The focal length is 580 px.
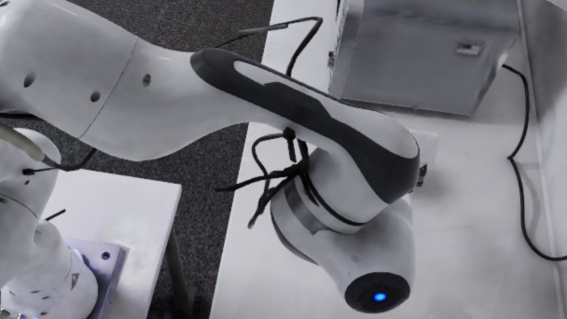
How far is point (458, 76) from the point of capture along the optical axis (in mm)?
1073

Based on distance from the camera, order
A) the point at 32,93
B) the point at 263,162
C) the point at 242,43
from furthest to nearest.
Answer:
1. the point at 242,43
2. the point at 263,162
3. the point at 32,93

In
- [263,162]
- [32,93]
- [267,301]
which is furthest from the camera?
[263,162]

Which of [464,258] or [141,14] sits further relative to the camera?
[141,14]

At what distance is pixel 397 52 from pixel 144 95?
642 mm

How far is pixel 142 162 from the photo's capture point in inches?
84.11

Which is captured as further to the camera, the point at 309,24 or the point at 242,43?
the point at 242,43

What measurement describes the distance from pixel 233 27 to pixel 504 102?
1559 millimetres

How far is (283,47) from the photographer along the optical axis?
1.265 metres

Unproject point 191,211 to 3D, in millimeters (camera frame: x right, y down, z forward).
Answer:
(-321, 181, 2040)

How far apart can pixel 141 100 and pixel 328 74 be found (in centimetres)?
77.0

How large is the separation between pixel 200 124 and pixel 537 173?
0.825 m

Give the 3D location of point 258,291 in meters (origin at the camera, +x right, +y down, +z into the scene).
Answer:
(-0.041, 0.217, 0.959)

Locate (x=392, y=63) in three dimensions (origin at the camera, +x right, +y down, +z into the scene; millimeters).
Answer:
(199, -175, 1066)

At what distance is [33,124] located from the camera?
2.199 meters

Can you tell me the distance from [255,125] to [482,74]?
17.10 inches

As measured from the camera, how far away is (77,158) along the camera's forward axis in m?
2.130

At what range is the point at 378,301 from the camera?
613mm

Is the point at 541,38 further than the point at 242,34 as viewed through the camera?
Yes

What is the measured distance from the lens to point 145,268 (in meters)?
1.161

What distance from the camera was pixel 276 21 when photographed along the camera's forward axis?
130.6cm

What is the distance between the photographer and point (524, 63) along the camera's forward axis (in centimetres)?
128.3

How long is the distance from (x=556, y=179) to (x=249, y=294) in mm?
595
